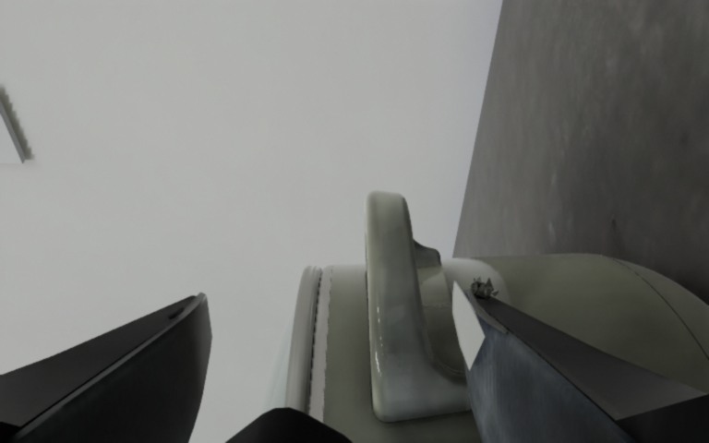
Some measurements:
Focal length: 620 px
Measured at the fingertips, my distance to the clear glass lid is 2.0 inches.
Measured at the fingertips, my distance to the spot at (380, 234) is 1.3 inches.
Measured at the fingertips, my distance to the spot at (325, 324) is 2.1 inches.
Measured at the fingertips, my distance to the spot at (706, 280) is 6.4 inches.
